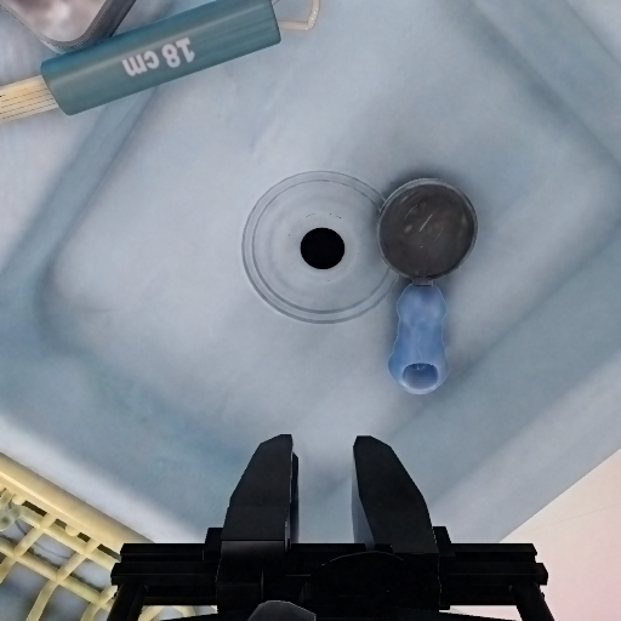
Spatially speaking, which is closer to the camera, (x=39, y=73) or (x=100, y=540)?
(x=39, y=73)

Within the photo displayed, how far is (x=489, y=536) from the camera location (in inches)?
8.14

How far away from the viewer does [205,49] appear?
135mm

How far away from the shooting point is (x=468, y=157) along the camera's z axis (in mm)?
211

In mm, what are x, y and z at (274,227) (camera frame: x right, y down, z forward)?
(-15, -34, 226)

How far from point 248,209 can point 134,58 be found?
89 millimetres

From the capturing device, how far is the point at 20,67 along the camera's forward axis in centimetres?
14.1

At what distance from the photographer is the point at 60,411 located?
20.3cm

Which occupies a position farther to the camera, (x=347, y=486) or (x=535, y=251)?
(x=347, y=486)

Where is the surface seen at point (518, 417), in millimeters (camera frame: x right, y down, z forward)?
(76, 39, 201)

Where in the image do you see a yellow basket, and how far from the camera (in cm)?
[35,491], 18.8 cm

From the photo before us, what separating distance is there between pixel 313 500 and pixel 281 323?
0.290 feet

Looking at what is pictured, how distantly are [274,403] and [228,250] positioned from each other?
75 millimetres

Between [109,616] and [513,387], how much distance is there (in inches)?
6.19

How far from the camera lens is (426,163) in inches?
8.35

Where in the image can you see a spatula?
[251, 24]

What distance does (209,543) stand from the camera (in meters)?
0.13

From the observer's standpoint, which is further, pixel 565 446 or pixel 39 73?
pixel 565 446

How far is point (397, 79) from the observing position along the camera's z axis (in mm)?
200
